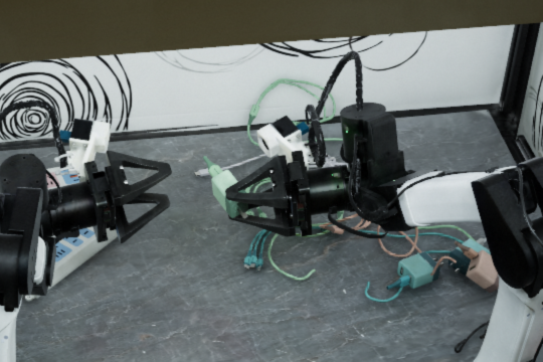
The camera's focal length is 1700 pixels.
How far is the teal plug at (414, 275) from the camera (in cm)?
241.3
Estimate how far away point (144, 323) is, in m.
2.290
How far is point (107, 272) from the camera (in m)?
2.367
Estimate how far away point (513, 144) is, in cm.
271.8
